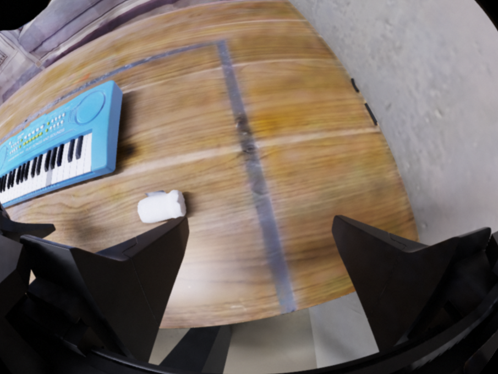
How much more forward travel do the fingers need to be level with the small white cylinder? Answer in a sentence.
The along-axis distance from the fingertips to the small white cylinder works out to 0.112 m.
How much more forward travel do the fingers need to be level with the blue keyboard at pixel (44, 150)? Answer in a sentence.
The along-axis distance from the fingertips to the blue keyboard works out to 0.154 m.
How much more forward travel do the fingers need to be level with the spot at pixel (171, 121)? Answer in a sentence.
The along-axis distance from the fingertips to the spot at pixel (171, 121) works out to 0.217 m.
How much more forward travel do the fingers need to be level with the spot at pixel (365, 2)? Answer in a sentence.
The along-axis distance from the fingertips to the spot at pixel (365, 2) works out to 0.193 m.
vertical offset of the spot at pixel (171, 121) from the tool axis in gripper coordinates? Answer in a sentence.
The up/down offset of the spot at pixel (171, 121) from the tool axis, in the tool frame, is 0.055 m up.
